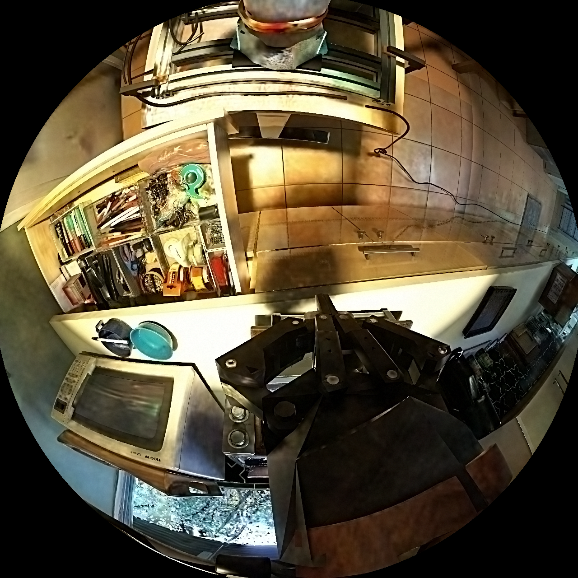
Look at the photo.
fingers -> the plastic bag located at (176, 155): lateral, vertical, depth? Reply in plain English.
=> The gripper-frame move from the fingertips to the plastic bag located at (176, 155) is 25.4 cm to the left, 21.9 cm up and 24.5 cm forward.
What's the hand-relative offset to pixel (122, 142)? Reply in plain English.
=> The TCP reaches pixel (122, 142) after a tool-frame translation of 33.4 cm to the left, 25.0 cm up and 15.5 cm forward.
In the wrist camera image, what side-to-side and up-down translation aligns the tool tip with pixel (299, 80)? Reply in plain English.
=> The gripper is lined up with pixel (299, 80) once it moves 0.1 cm to the left and 36.6 cm up.
side-to-side offset of pixel (271, 277) from fingertips
Reply in plain English.
=> With respect to the gripper tips, the lateral displacement of pixel (271, 277) is 6.1 cm to the left.
What is the projected distance from the fingertips to pixel (271, 277) along the approach direction? Reply in plain English.
=> Depth-wise, along the approach, pixel (271, 277) lies in front of the fingers by 31.2 cm.
If the end effector travels 49 cm straight along where it's pointed, does it stop short of pixel (299, 80)? True or false?
=> False
